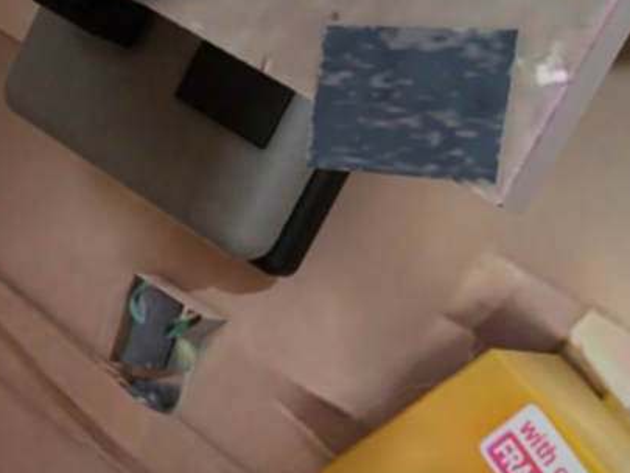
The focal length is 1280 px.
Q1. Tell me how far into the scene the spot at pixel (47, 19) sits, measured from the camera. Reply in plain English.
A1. The spot at pixel (47, 19) sits about 1.69 meters away.

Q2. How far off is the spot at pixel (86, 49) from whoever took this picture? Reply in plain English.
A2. Roughly 1.65 meters from the viewpoint.

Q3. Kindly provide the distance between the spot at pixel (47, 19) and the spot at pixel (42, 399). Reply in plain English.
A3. Somewhere around 0.54 meters.

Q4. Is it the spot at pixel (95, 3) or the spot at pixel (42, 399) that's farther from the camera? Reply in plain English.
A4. The spot at pixel (42, 399), by depth.

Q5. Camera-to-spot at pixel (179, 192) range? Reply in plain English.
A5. 1.56 meters or so.

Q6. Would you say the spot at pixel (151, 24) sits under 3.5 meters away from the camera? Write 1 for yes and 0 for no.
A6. 1

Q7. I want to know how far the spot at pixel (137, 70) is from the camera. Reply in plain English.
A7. I'd estimate 1.61 meters.

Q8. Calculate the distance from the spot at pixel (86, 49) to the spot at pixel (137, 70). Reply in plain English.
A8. Best guess: 0.09 meters.

